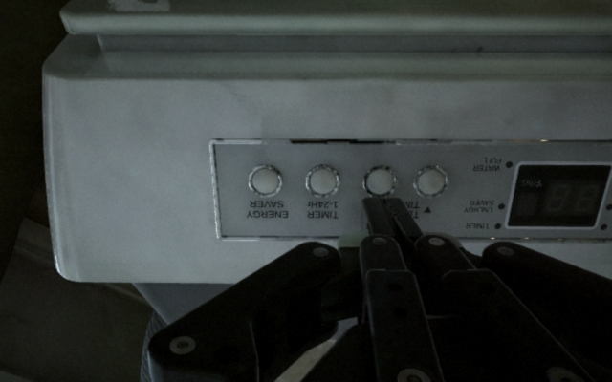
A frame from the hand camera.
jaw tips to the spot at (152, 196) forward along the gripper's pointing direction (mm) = 23
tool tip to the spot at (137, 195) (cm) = 11
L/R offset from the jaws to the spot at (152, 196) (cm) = left: 10
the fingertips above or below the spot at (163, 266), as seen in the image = above
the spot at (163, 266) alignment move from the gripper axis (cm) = left: 10, down: 4
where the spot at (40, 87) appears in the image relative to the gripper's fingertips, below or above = above
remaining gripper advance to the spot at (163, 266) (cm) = 2
